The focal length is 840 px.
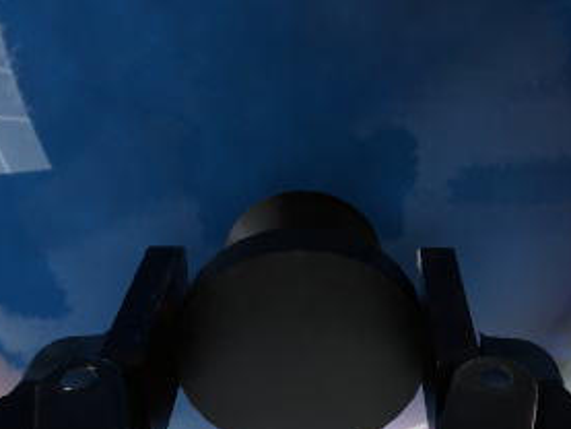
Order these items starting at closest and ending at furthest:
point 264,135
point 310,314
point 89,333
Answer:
1. point 310,314
2. point 264,135
3. point 89,333

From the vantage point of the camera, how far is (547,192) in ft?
0.591

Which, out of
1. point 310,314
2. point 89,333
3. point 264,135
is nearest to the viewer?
point 310,314

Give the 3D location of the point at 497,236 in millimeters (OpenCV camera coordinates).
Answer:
(47, 5, 182)

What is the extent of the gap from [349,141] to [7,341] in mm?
108

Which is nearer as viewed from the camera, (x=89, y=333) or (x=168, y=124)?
(x=168, y=124)

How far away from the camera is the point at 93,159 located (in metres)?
0.177

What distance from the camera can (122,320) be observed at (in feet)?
0.450

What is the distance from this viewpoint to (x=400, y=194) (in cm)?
17.3

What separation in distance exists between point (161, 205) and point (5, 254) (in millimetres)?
45

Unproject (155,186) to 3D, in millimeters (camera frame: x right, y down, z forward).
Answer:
(-27, -6, 176)

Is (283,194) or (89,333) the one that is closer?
(283,194)

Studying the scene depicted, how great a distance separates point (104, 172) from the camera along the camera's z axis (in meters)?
0.177

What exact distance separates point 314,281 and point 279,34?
51 millimetres

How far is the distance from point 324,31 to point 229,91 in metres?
0.022

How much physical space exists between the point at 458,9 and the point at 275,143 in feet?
0.148

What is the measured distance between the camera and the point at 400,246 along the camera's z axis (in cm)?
17.9

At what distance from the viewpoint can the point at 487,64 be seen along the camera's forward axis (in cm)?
16.7

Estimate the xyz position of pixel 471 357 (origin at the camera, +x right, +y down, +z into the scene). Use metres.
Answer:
(0.028, 0.022, 0.125)

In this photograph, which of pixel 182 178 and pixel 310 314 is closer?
pixel 310 314

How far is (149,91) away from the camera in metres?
0.169

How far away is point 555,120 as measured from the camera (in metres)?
0.174

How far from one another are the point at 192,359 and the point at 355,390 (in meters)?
0.030
